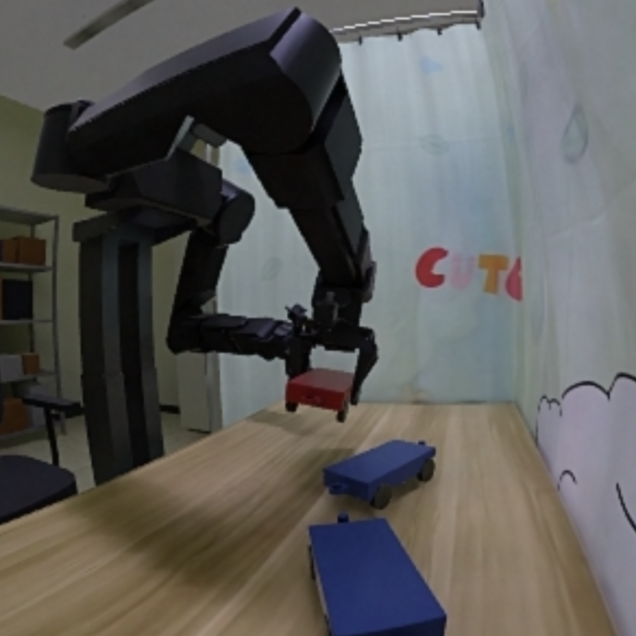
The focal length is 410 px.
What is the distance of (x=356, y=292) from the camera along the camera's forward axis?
54.7 cm

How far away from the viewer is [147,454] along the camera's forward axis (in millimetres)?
743

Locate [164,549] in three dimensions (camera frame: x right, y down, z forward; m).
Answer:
(-0.157, 0.238, 0.356)

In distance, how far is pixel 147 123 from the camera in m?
0.335

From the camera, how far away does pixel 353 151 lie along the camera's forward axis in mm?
392

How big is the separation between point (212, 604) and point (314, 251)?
1.254ft

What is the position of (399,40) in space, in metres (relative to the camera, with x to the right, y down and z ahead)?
(0.231, -0.791, 0.973)

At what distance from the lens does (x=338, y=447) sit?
690 millimetres

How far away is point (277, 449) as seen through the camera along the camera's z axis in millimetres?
687

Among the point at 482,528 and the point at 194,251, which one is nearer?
the point at 482,528

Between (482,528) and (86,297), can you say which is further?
(86,297)

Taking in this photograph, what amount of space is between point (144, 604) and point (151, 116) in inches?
16.84

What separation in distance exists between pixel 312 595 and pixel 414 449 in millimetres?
280

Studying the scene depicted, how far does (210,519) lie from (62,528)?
0.583ft

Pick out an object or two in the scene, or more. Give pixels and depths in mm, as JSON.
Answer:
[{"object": "red toy carriage", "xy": [319, 393], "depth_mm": 489}, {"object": "blue toy carriage", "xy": [390, 613], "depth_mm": 214}]

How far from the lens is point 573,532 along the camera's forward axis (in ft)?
1.079

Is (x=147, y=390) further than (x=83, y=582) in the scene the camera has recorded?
Yes

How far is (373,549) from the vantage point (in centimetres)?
29.5
